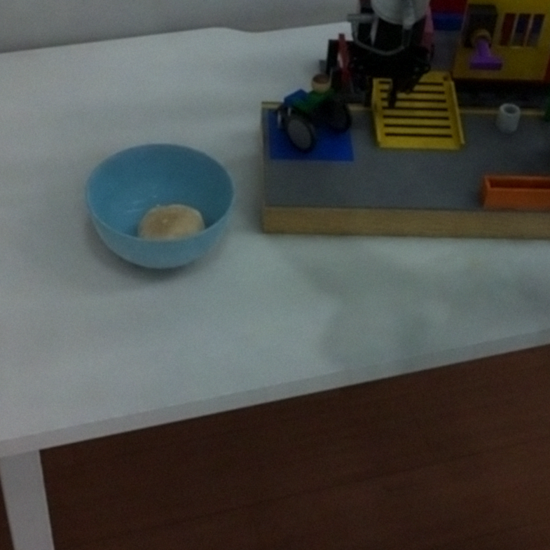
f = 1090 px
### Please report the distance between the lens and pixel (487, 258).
roughly 1156 mm

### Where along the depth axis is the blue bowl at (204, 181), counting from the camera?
roughly 1150 mm

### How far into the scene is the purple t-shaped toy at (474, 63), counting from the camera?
roughly 1187 mm

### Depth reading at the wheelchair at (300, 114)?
roughly 1167 mm

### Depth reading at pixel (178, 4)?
roughly 1402 mm

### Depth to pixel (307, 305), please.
roughly 1093 mm

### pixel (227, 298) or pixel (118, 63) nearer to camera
pixel (227, 298)

